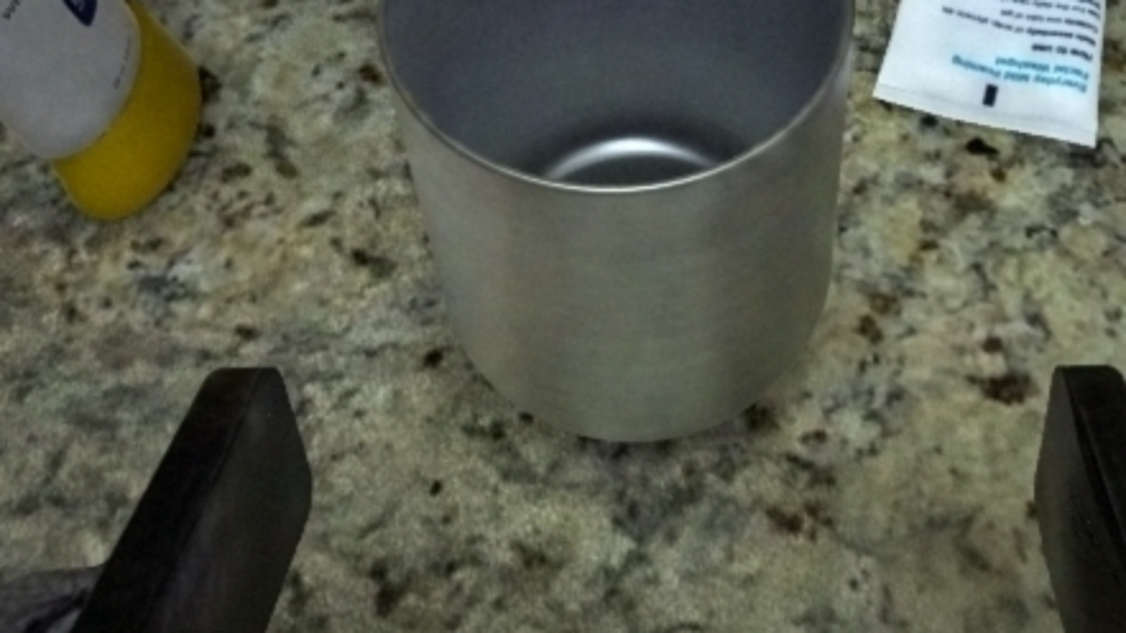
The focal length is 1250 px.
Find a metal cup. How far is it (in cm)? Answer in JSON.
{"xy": [680, 80], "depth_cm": 29.2}
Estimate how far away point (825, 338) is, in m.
0.297
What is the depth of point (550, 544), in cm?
26.9
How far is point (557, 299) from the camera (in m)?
0.215
